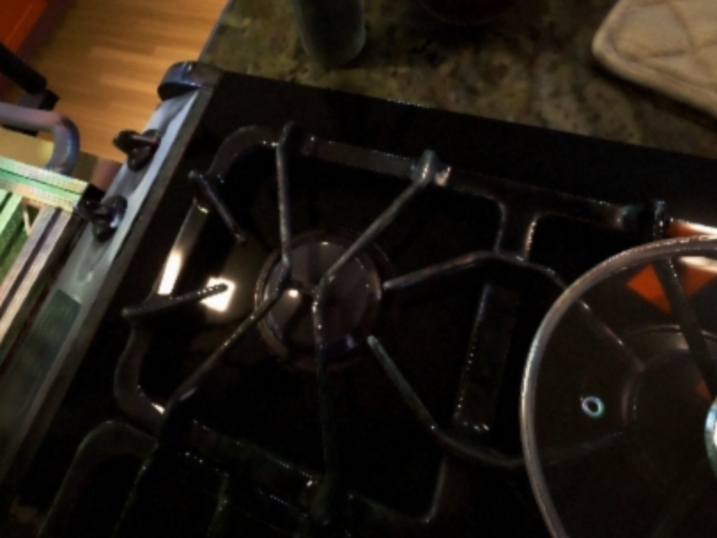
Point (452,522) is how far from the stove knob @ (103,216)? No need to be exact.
Around 34 cm.

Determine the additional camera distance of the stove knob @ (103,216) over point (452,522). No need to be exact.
10 cm more distance.

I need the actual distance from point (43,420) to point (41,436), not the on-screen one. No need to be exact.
About 1 cm apart.

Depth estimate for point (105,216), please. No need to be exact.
34 cm from the camera.

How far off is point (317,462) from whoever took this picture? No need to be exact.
Somewhere near 28 cm.

